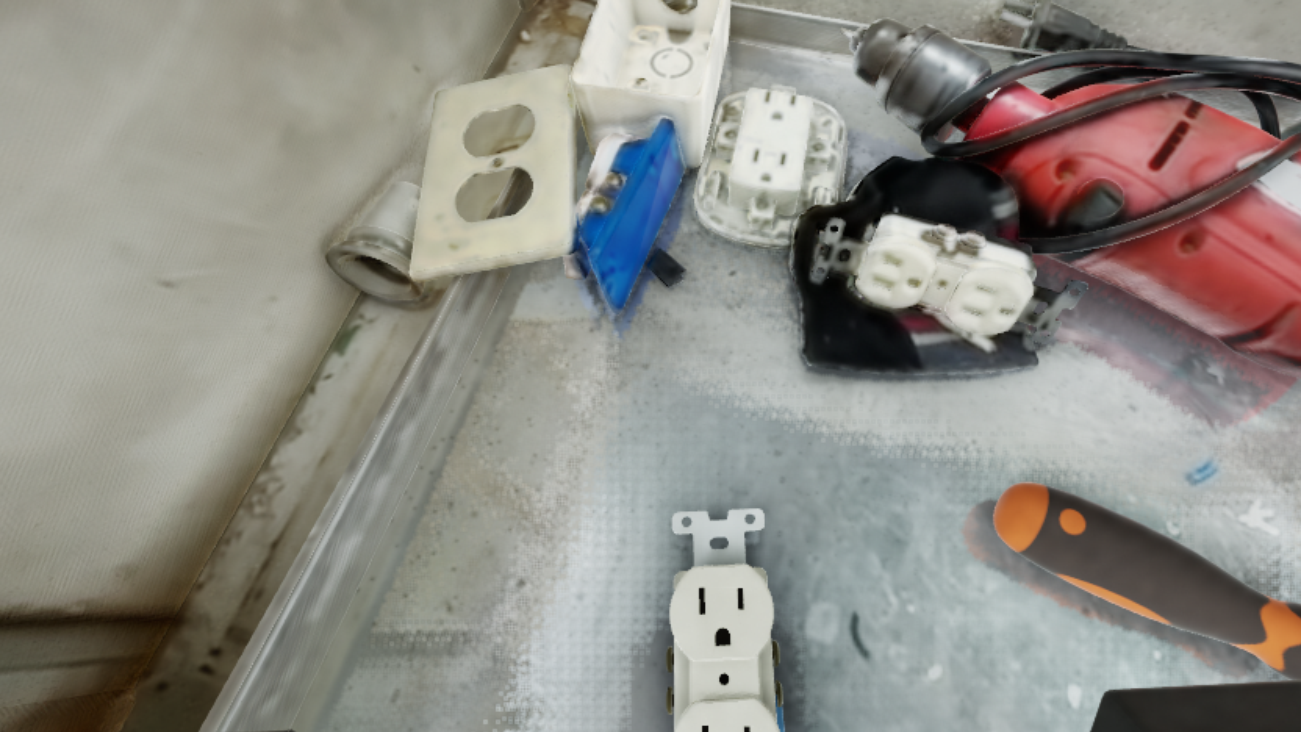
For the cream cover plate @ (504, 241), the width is 7.2 centimeters.
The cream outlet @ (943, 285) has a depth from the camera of 25.0 centimeters.
